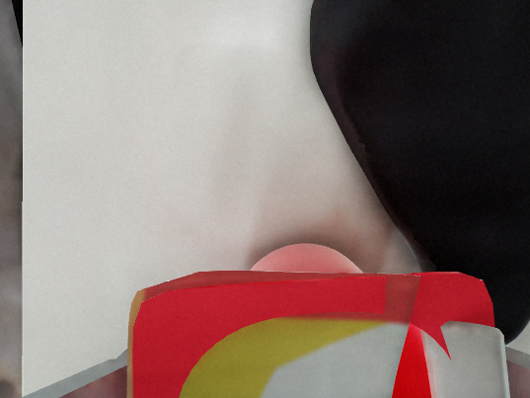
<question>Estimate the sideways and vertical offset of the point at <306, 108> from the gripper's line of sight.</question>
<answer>right: 0.1 centimetres, then up: 7.8 centimetres</answer>
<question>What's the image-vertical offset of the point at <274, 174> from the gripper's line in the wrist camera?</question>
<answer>up: 5.3 centimetres</answer>
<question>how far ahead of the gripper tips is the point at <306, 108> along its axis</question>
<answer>~1.8 centimetres</answer>
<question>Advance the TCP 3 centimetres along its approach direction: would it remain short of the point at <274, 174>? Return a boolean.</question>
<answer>false</answer>
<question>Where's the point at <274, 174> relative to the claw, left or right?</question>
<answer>left</answer>
